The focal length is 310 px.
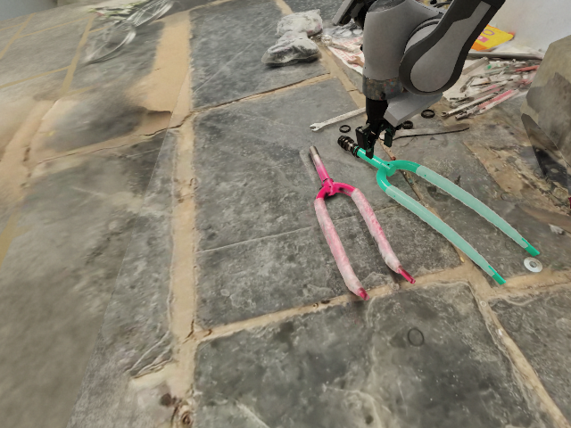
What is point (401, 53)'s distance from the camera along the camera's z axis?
0.61 meters

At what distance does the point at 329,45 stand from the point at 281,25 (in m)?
0.30

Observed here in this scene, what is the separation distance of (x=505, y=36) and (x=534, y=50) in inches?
4.43

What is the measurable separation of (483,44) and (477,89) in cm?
26.7

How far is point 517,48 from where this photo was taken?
1.14 m

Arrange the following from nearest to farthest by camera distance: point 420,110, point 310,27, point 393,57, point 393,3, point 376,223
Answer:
point 393,3 → point 393,57 → point 420,110 → point 376,223 → point 310,27

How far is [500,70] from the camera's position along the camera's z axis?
1.07 m

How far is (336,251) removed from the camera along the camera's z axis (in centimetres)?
70.5

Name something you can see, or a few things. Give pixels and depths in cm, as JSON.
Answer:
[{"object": "teal bicycle fork", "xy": [479, 259], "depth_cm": 64.2}, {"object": "pink bicycle fork", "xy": [378, 235], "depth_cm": 70.7}, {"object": "long grey rod", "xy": [516, 56], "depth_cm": 108.0}]

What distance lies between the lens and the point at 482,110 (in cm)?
95.5

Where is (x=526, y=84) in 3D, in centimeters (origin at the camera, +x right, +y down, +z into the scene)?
(77.4, -41.7, 100.9)

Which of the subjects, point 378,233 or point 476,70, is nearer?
point 378,233

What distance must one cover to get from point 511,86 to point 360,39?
0.65 m

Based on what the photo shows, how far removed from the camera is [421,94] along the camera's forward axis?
22.15 inches

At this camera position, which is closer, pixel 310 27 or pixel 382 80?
pixel 382 80

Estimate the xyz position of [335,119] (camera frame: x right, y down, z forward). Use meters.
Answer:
(0.165, -0.314, 1.050)

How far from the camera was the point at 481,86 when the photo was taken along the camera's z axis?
1.04 meters

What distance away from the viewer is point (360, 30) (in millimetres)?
1405
